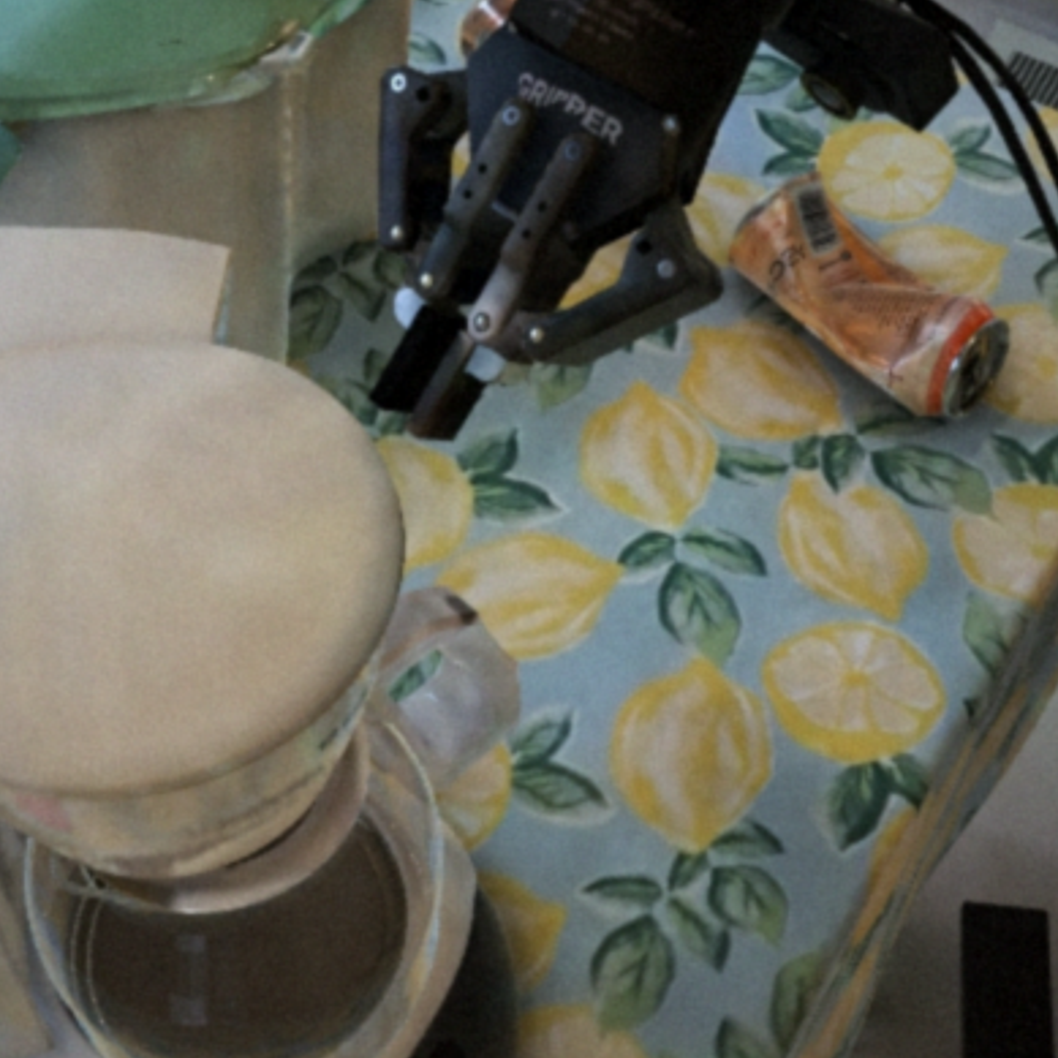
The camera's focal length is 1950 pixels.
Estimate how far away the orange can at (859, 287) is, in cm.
97.5
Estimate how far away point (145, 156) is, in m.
0.816
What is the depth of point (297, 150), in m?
0.930
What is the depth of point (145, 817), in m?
0.524
